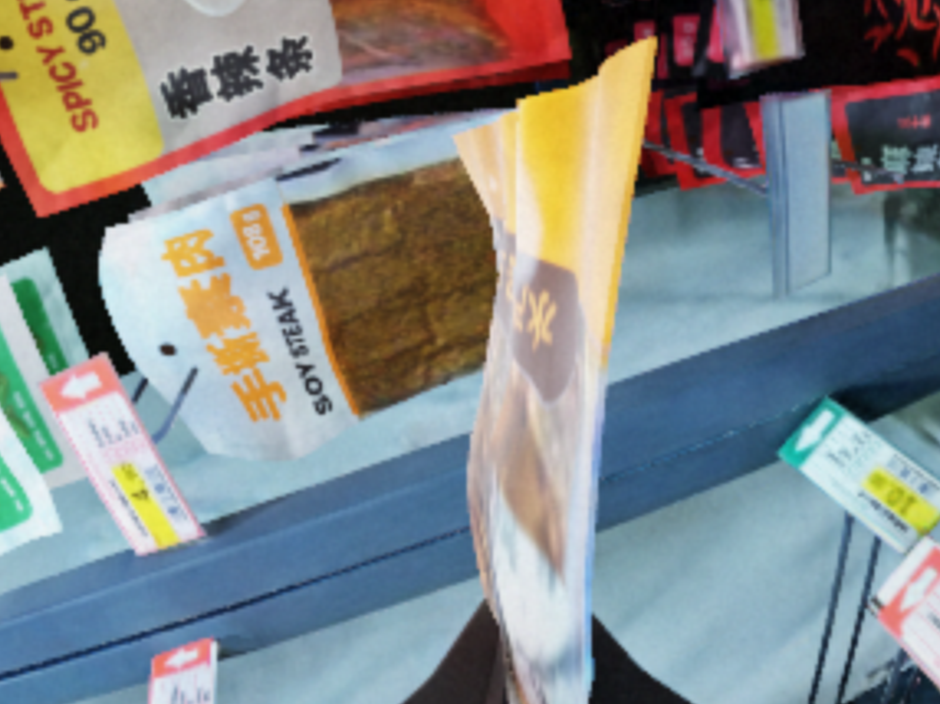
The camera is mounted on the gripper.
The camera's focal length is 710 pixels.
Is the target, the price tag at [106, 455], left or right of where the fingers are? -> left
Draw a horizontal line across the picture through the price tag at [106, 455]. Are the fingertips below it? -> yes
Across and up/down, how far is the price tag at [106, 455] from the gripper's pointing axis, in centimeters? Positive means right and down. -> -17.9, 4.9
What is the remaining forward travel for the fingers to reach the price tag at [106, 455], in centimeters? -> 15.8
